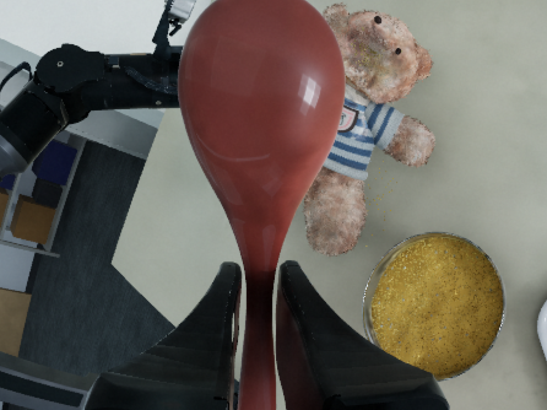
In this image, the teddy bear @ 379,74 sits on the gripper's right.
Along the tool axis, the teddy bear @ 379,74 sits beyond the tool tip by 28.7 centimeters.
